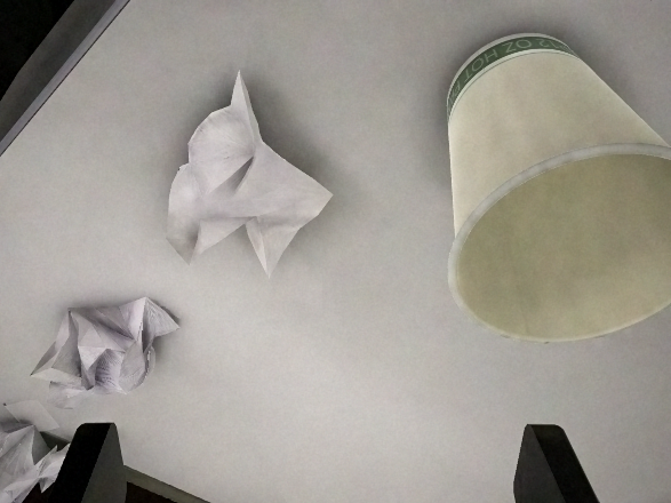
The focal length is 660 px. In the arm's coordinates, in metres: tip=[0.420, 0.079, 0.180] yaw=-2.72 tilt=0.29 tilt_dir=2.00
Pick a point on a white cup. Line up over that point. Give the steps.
White cup: at (574, 231)
Spot straight below the gripper: (311, 53)
Offset right in the image ≈ 0.109 m
Offset up in the image ≈ -0.050 m
Image right, in the arm's axes = (cos(yaw), sin(yaw)) = (cos(-2.72), sin(-2.72)) = (-0.912, -0.409)
Image up, in the arm's axes = (-sin(yaw), cos(yaw)) = (0.409, -0.912)
Move = offset right × image right + offset up × image up = 0.109 × (-0.912, -0.409) + (-0.050) × (0.409, -0.912) = (-0.120, 0.001) m
Target = tip + move = (0.420, 0.079) + (-0.120, 0.001) = (0.300, 0.080) m
Distance to move = √((-0.120)² + 0.001²) = 0.120 m
Lined up before the move (within 0.02 m)? 0.120 ≥ 0.02, so no
